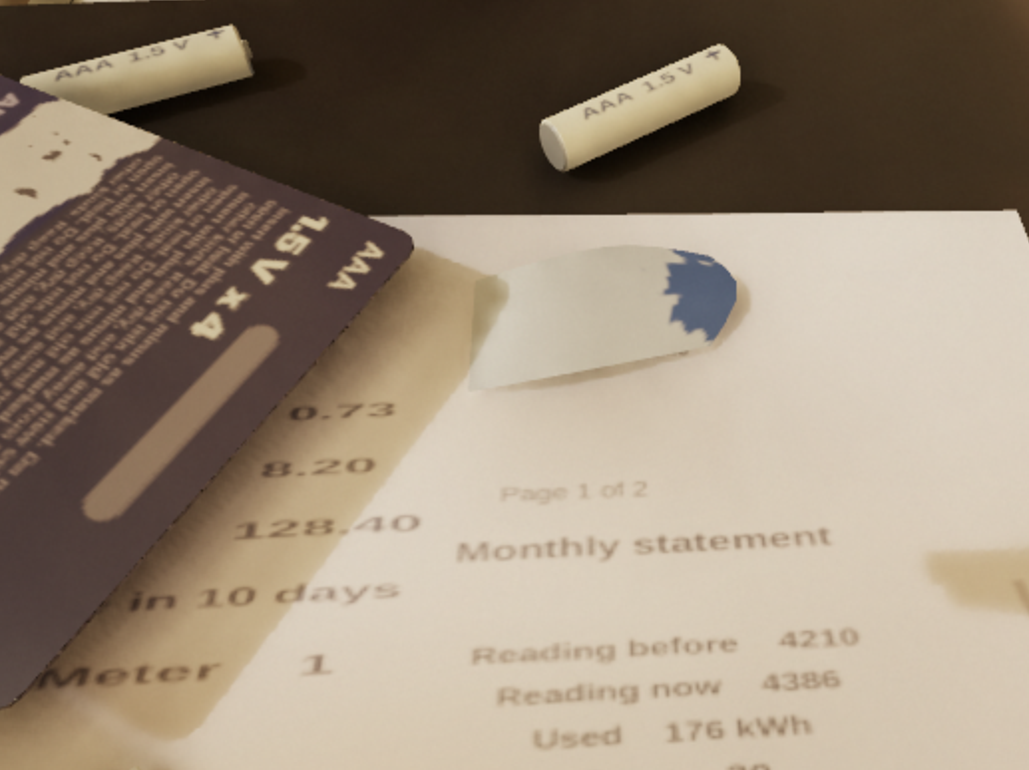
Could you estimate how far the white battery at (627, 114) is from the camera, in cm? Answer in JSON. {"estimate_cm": 16.4}
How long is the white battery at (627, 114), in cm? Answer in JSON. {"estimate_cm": 4.4}
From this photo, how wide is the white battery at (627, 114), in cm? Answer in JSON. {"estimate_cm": 1.0}
